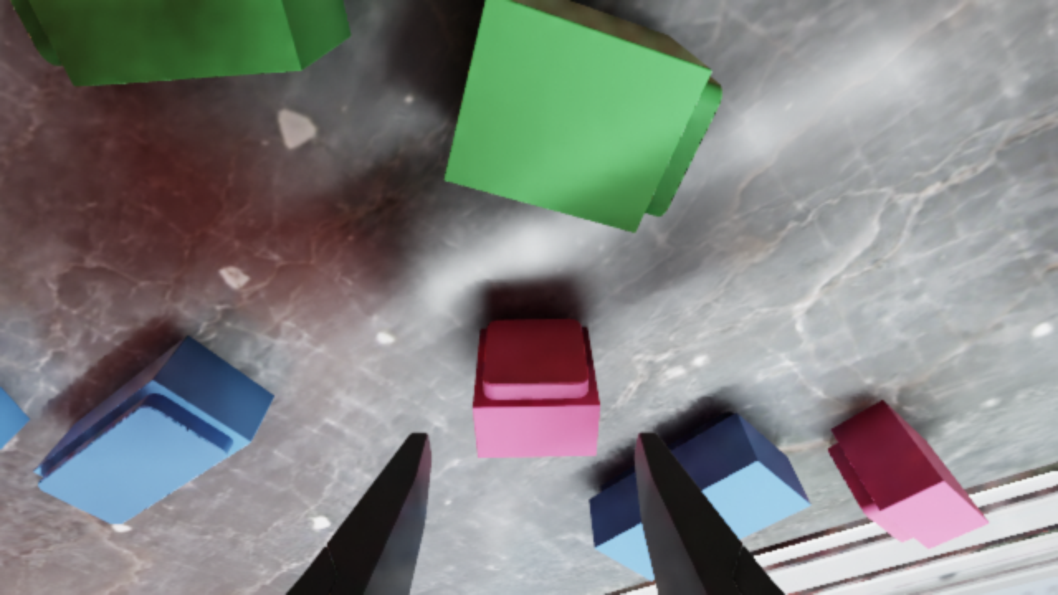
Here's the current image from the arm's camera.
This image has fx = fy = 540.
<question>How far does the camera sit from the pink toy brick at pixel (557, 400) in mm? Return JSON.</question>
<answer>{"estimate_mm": 135}</answer>
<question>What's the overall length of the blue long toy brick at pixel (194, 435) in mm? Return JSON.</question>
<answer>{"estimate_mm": 66}</answer>
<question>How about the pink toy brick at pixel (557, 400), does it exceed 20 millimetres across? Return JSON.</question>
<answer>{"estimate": true}</answer>
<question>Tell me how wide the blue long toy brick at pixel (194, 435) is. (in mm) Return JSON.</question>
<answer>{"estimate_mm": 35}</answer>
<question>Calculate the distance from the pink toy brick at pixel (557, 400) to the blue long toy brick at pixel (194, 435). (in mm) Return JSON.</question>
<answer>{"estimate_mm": 101}</answer>
